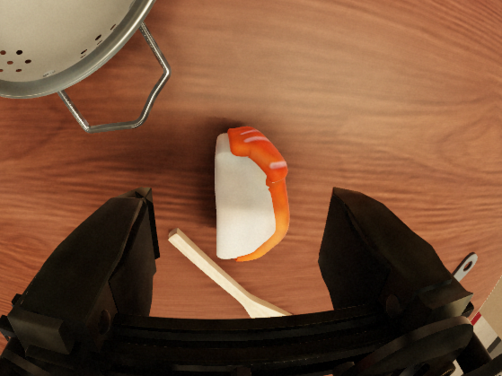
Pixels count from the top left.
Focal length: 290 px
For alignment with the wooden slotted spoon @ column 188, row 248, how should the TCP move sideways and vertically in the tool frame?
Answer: You'd go 21 millimeters left and 44 millimeters down.
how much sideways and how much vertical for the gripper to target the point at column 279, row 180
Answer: You'd go 16 millimeters right and 5 millimeters up.
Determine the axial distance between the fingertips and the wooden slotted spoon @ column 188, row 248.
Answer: 44 millimeters ahead.
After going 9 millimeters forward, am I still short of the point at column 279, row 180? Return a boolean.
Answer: True
